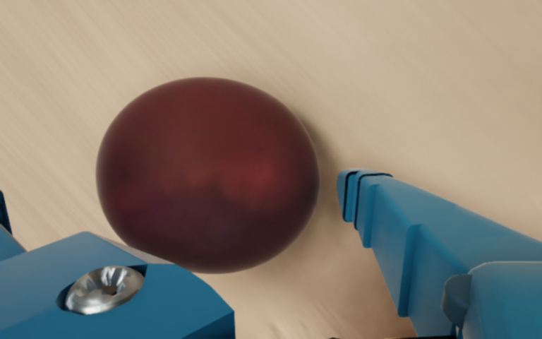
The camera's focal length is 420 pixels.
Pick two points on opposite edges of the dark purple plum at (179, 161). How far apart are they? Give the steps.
True span ≈ 5.0 cm
Endpoints: (105, 131), (311, 216)
Span in the image = sqrt((311 - 105)^2 + (216 - 131)^2) = 223 px
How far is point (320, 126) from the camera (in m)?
0.120
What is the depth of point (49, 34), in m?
0.151
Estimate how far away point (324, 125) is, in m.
0.120
